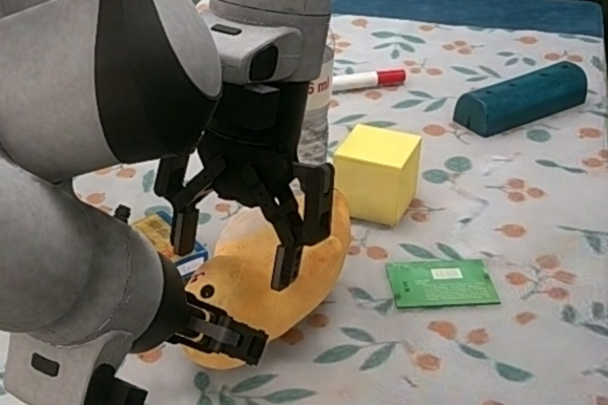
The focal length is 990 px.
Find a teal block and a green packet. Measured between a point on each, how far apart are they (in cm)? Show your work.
Teal block: pixel (531, 87), depth ≈ 116.2 cm
Green packet: pixel (425, 285), depth ≈ 91.9 cm
Offset in the image plane ≈ 29.7 cm
Depth offset = 116.2 - 91.9 = 24.3 cm
Straight-line distance = sqrt(offset in the image plane^2 + depth offset^2) = sqrt(29.7^2 + 24.3^2) = 38.4 cm
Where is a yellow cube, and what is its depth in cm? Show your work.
Position in the image: (375, 193)
Edges: (365, 220), (383, 129)
Size in the image = sqrt((383 - 365)^2 + (220 - 129)^2) = 93 px
Real size ≈ 9.7 cm
Depth = focal length * real size / size in the image = 990 * 9.7 / 93 = 103.3 cm
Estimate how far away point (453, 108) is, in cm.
120.5
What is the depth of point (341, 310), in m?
0.899
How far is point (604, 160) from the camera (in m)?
1.104
